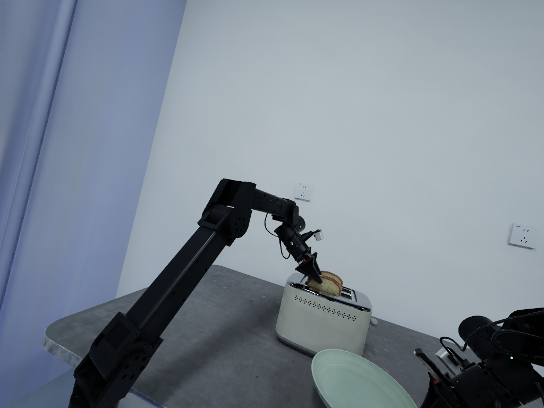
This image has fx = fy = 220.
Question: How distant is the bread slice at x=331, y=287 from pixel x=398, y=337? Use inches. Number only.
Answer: 18.7

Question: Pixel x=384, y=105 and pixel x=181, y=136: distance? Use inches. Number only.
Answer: 45.0

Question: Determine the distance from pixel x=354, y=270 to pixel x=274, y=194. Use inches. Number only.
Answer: 21.3

